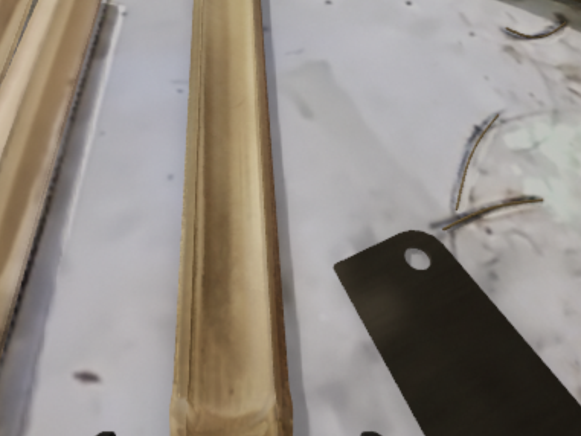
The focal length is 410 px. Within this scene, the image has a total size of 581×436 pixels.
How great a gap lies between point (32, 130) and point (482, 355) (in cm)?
21.0

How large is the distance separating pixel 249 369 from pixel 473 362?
0.079 meters

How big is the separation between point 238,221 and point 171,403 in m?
0.073

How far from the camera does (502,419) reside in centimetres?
15.1

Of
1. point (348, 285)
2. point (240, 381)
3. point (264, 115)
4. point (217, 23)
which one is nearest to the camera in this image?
point (240, 381)

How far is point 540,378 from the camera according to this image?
160mm

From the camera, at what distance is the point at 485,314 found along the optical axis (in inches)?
6.68

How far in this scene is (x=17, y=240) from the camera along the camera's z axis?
5.95 inches

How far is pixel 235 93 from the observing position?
0.203 meters

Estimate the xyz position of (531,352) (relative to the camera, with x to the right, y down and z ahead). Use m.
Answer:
(0.083, 0.048, 0.164)

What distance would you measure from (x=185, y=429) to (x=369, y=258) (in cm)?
9.5

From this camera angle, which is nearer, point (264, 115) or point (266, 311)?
point (266, 311)

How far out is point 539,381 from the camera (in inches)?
6.27

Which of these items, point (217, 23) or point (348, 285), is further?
point (217, 23)

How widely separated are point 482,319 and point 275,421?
8.6 cm

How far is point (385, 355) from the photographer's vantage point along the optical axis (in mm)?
157

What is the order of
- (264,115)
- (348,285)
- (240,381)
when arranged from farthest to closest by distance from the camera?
(264,115), (348,285), (240,381)

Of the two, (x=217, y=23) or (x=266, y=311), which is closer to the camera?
(x=266, y=311)

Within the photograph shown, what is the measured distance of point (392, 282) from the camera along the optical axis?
17.2 centimetres

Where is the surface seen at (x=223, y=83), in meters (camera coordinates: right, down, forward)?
(-0.036, -0.069, 0.206)

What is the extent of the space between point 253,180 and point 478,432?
0.390ft

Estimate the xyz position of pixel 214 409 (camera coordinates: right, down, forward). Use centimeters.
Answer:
(-2.7, 6.4, 13.8)

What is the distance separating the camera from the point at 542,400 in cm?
15.6
